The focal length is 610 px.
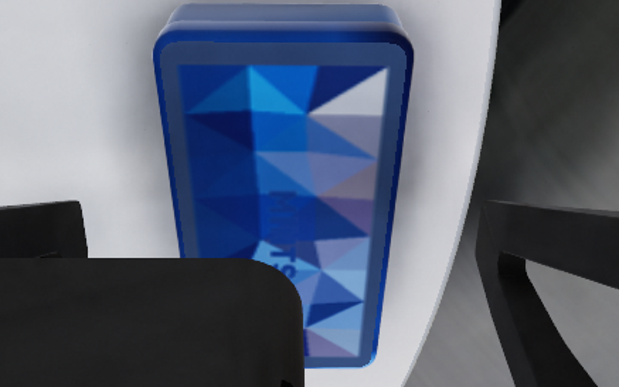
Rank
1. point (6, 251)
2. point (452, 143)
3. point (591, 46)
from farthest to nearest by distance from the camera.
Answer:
point (591, 46) → point (452, 143) → point (6, 251)

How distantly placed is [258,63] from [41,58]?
0.173 ft

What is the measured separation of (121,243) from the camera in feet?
0.52

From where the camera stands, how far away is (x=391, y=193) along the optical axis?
12.7cm

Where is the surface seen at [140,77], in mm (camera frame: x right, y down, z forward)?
(-37, -26, 133)

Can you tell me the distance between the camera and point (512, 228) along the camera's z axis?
0.387ft

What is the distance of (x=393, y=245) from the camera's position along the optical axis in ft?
0.53

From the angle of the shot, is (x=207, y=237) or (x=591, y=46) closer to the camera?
(x=207, y=237)

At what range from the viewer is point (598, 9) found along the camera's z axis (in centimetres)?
50.2

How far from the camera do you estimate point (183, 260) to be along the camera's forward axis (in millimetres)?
56

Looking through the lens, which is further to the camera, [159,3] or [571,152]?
[571,152]

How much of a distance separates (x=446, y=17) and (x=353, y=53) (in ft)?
0.10

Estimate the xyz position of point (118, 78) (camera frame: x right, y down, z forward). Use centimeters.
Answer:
(-4.2, -2.5, 13.3)

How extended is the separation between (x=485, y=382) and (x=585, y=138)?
9.42 inches

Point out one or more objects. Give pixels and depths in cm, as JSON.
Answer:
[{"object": "blue rectangular case", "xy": [286, 149], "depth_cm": 12.1}]

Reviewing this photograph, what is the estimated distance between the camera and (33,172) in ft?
0.48

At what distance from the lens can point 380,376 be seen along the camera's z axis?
7.60 inches

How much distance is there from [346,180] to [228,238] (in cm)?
3.0
